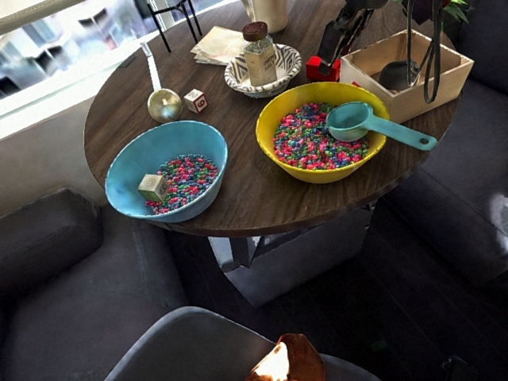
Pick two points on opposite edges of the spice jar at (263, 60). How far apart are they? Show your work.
True size ≈ 5.4 cm
Edge pixels: (246, 64), (274, 58)
Size in the image = √((274 − 246)² + (64 − 58)²) = 29 px
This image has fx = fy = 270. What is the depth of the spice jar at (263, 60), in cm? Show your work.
Distance = focal length × true size / size in the image = 270 × 5.4 / 29 = 50.3 cm
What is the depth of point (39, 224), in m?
1.084
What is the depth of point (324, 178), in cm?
35.1
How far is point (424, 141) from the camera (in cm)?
40.2
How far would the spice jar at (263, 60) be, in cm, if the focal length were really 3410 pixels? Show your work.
Distance = focal length × true size / size in the image = 3410 × 5.4 / 29 = 635.0 cm
